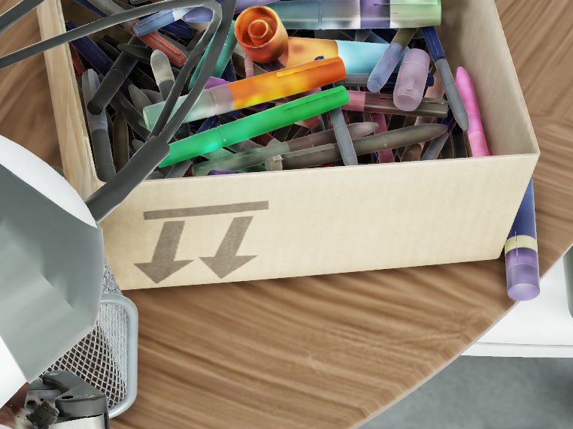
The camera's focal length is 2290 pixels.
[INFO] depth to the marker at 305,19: 128 cm.
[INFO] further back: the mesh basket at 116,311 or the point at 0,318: The mesh basket at 116,311.
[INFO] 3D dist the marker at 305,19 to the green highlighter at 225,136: 11 cm.
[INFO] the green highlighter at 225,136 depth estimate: 121 cm.
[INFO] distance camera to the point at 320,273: 125 cm.
